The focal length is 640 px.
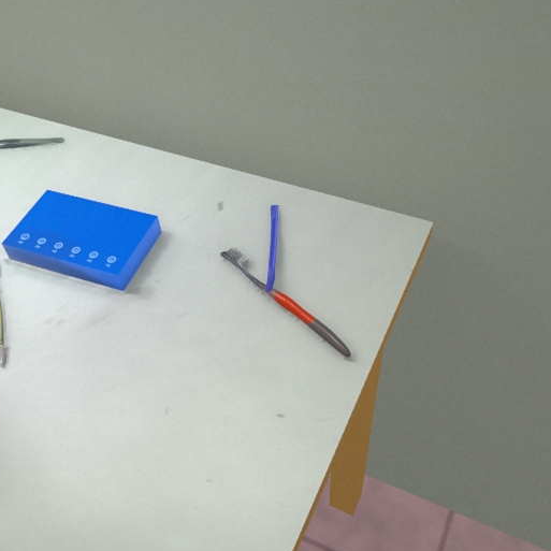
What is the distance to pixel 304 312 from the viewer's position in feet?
2.084

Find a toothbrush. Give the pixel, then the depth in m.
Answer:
(277,296), 0.649 m

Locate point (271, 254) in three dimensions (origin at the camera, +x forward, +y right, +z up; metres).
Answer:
(0.687, -0.005, 0.023)

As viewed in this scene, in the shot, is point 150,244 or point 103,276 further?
point 150,244

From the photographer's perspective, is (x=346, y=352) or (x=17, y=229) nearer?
(x=346, y=352)

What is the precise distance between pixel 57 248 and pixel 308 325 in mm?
286

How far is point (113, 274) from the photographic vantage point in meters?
0.660

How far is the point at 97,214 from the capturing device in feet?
2.360

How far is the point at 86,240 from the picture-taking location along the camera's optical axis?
0.694 metres

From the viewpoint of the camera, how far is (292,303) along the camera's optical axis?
642mm

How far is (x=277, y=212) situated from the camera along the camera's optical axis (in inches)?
29.06

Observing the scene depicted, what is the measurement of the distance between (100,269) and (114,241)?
1.60 inches

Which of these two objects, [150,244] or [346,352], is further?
[150,244]

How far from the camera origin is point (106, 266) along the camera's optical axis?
0.667 m

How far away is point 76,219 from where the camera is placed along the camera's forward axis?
715 millimetres

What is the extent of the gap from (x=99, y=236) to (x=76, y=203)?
66mm

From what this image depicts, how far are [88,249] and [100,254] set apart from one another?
16 millimetres

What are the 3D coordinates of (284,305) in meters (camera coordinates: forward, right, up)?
(0.645, 0.008, -0.030)
